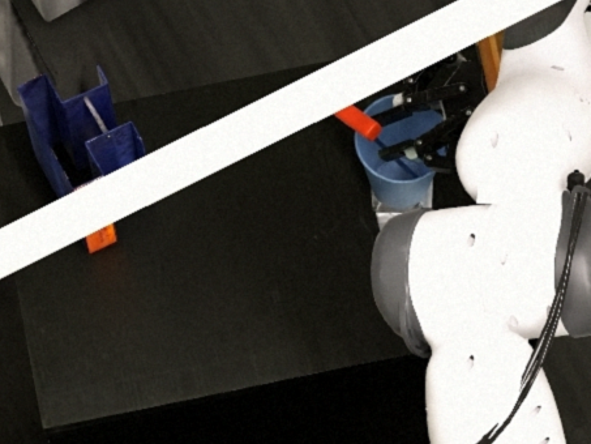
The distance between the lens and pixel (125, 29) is 15.8 feet.
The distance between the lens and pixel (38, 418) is 15.3 feet.
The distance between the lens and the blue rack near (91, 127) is 11.9 feet.
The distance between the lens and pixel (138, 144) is 11.7 feet.
